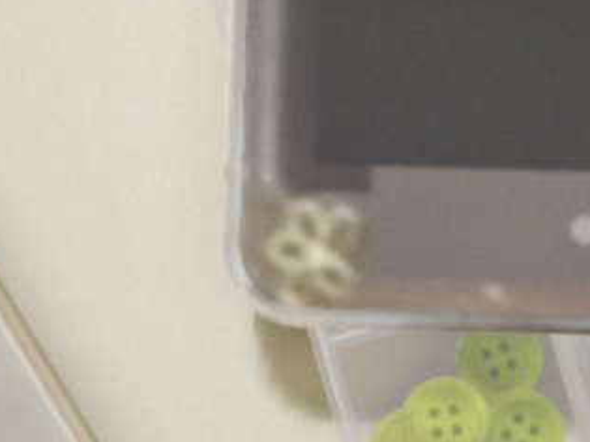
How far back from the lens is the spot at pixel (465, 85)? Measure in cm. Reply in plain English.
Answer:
Along the camera's viewing axis, the spot at pixel (465, 85) is 16.9cm out.
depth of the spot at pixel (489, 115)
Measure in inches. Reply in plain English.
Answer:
The z-distance from the camera to the spot at pixel (489, 115) is 6.6in.
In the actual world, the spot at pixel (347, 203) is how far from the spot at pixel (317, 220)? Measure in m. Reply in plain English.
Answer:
Taking depth into account, the spot at pixel (347, 203) and the spot at pixel (317, 220) are 0.004m apart.
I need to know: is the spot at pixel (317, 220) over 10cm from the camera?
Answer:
Yes
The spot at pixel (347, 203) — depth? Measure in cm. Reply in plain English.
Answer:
The spot at pixel (347, 203) lies at roughly 16.9cm from the camera.
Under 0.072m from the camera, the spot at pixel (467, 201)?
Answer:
No
